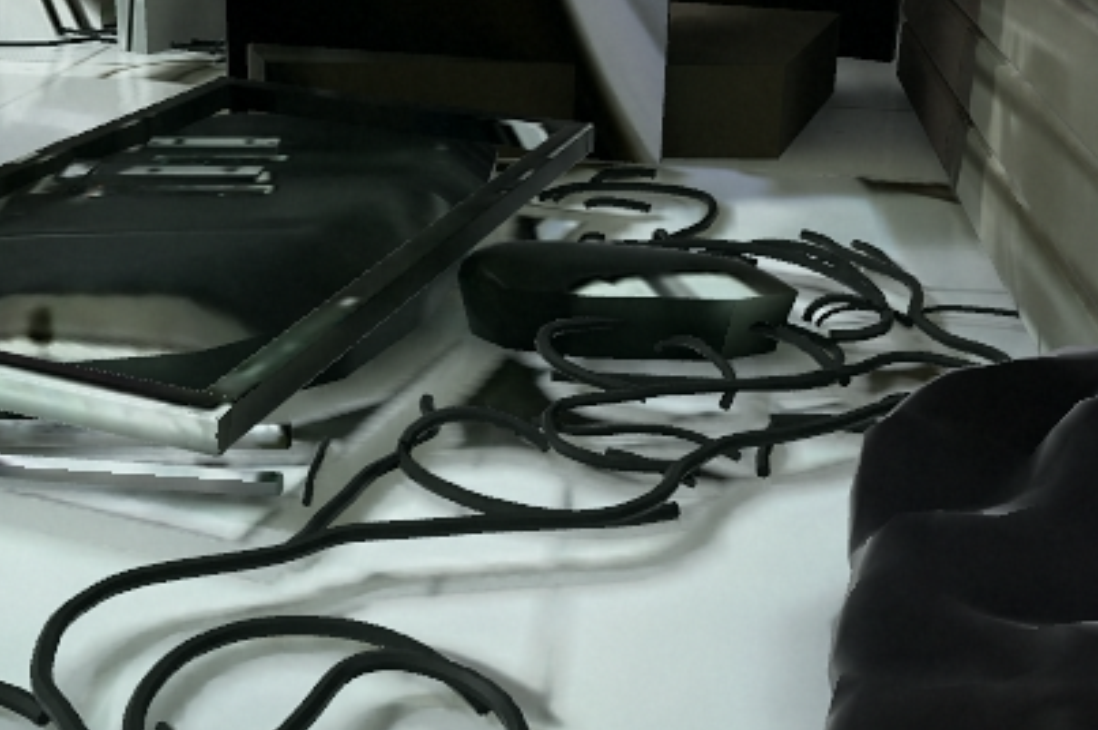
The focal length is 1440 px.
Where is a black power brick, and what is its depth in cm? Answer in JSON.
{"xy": [562, 273], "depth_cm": 72.7}
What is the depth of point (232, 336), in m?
0.657
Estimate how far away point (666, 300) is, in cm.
71.7
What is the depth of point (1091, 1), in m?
0.665
